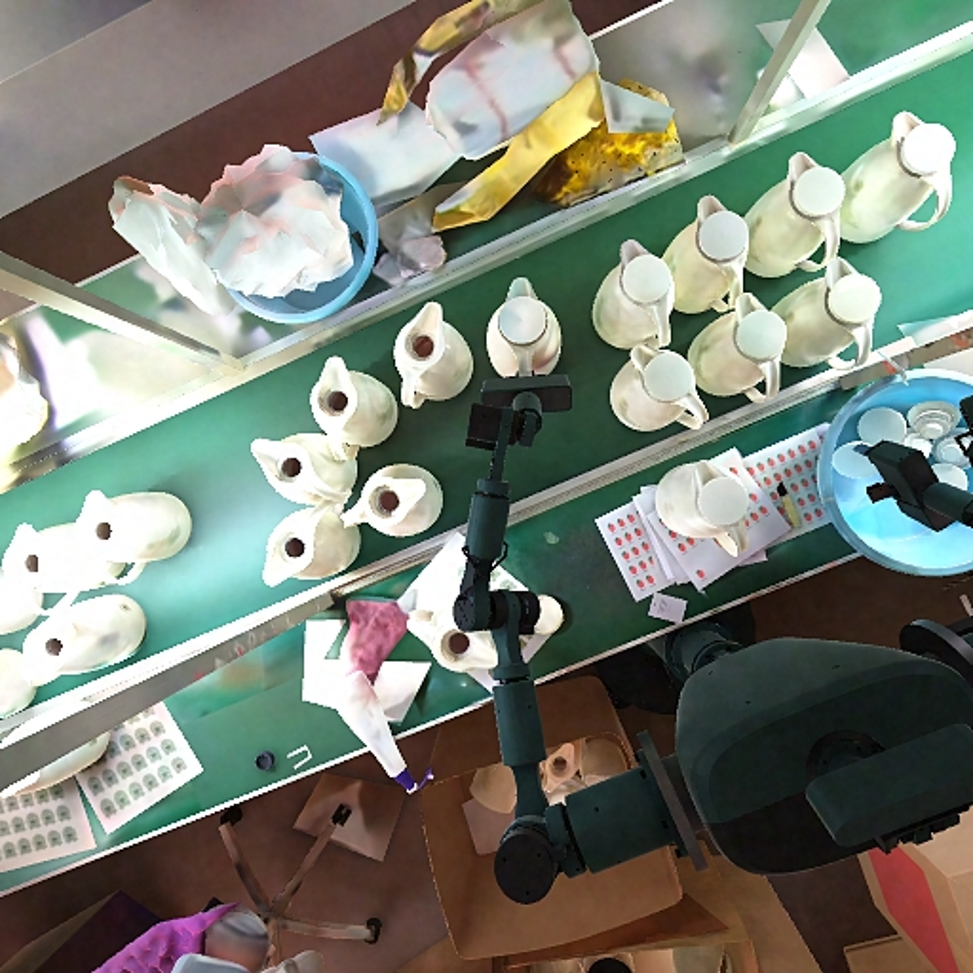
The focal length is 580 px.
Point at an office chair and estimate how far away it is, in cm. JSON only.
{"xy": [255, 939], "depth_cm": 153.3}
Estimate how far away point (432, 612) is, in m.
1.199
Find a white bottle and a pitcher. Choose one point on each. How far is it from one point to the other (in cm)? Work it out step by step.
White bottle: pixel (367, 726), depth ≈ 119.5 cm
Pitcher: pixel (500, 354), depth ≈ 109.8 cm
Offset across the image ≈ 78.8 cm
Depth offset = 119.5 − 109.8 = 9.7 cm
Distance = √(offset across the image² + depth offset²) = √(78.8² + 9.7²) = 79.4 cm
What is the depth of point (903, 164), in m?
1.007
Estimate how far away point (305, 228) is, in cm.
108.1
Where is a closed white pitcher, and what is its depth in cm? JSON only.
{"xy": [629, 388], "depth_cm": 108.3}
